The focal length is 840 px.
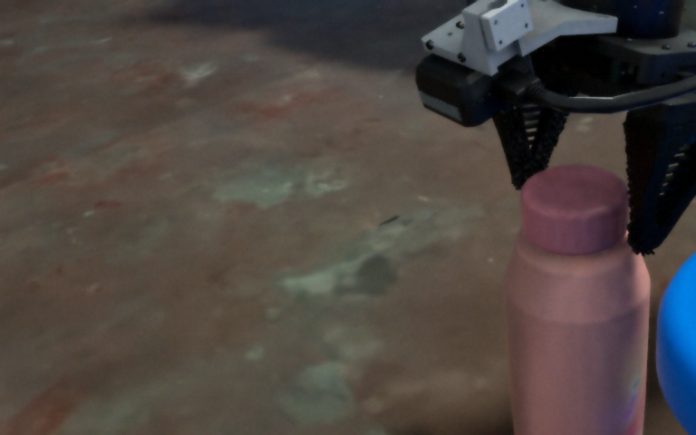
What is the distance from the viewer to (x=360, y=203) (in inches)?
34.13

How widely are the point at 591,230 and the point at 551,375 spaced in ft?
0.290

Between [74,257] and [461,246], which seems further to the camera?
[74,257]

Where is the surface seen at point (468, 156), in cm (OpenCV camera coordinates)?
(13.1, -6.7, 91.9)

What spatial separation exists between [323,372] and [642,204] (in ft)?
1.100

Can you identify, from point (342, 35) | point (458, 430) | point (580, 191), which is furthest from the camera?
point (342, 35)

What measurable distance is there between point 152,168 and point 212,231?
19.3 cm

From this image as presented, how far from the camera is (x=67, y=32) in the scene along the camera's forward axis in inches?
61.90

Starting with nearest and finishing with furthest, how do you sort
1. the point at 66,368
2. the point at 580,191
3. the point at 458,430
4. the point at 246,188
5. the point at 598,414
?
the point at 580,191, the point at 598,414, the point at 458,430, the point at 66,368, the point at 246,188

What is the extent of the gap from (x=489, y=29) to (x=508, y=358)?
0.222m

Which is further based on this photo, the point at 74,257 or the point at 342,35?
the point at 342,35

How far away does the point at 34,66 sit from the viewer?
1.423m

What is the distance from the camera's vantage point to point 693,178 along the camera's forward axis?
39.2 centimetres

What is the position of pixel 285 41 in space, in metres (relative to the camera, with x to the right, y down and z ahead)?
(-0.099, -0.280, 1.340)

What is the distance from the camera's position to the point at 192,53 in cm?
135.9

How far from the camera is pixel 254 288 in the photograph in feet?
2.508

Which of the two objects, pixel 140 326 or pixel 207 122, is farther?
pixel 207 122

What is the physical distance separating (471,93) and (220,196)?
0.597 metres

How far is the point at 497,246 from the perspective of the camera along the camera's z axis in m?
0.764

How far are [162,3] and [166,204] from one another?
838mm

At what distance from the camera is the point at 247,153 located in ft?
3.308

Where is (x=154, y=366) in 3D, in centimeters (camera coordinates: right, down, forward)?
(-15.8, 12.2, 69.0)

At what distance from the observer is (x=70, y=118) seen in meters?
1.195
